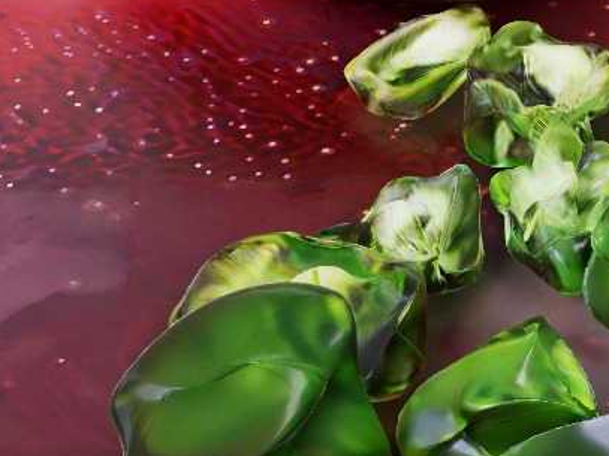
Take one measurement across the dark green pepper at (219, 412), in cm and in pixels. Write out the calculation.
True size ≈ 9.3 cm
Opposite edges: (119, 439), (360, 376)
Size in pixels = sqrt((360 - 119)^2 + (439 - 376)^2) = 249 px
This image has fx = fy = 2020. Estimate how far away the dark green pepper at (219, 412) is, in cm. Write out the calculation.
Distance from the camera = focal length * true size / size in pixels = 2020 * 9.3 / 249 = 75.4 cm
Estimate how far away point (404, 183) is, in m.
0.908
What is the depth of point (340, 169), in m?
0.973
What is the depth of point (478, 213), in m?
0.875
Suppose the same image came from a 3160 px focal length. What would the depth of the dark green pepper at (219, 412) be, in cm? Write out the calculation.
Distance from the camera = focal length * true size / size in pixels = 3160 * 9.3 / 249 = 118.0 cm
